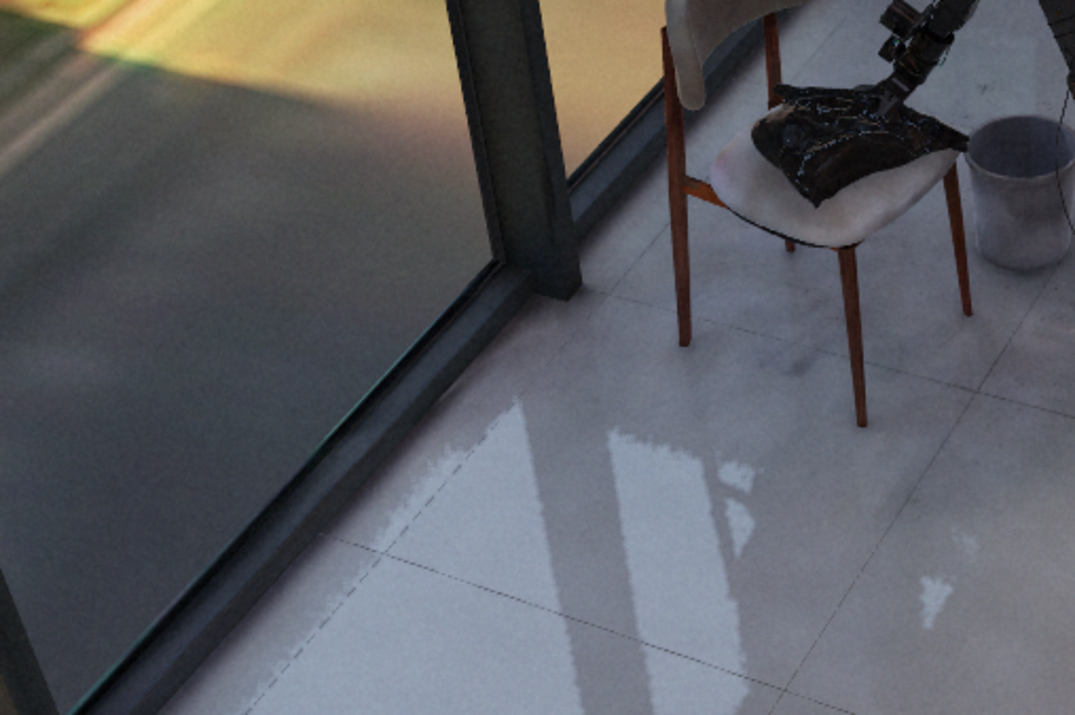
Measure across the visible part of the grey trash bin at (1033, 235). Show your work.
Physical span ~ 31.0 cm
Opposite edges: (1022, 114), (1022, 270)
Apparent span = 270 - 114 = 156 px
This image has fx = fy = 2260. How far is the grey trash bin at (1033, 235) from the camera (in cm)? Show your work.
Depth = focal length * physical span / apparent span = 2260 * 31.0 / 156 = 449.1 cm
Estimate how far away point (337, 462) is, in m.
4.14
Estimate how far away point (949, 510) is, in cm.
395.9
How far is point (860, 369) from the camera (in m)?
4.08
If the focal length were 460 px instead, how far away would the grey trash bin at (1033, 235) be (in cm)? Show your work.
Depth = focal length * physical span / apparent span = 460 * 31.0 / 156 = 91.4 cm
